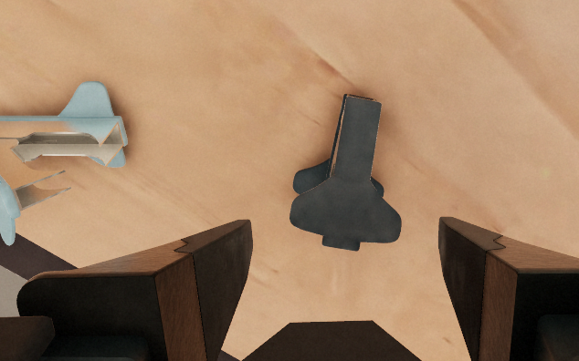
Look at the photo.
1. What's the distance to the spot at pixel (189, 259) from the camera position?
14.9 centimeters.
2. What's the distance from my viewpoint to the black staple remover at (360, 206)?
It's about 20.7 centimeters away.
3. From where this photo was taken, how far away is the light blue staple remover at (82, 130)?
Estimated at 23.1 centimeters.
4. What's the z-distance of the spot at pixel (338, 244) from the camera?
I'd estimate 20.6 centimeters.
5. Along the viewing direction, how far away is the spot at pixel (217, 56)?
Close to 22.5 centimeters.
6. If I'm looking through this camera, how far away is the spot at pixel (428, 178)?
Approximately 24.6 centimeters.
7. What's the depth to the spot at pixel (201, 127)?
24.2 centimeters.
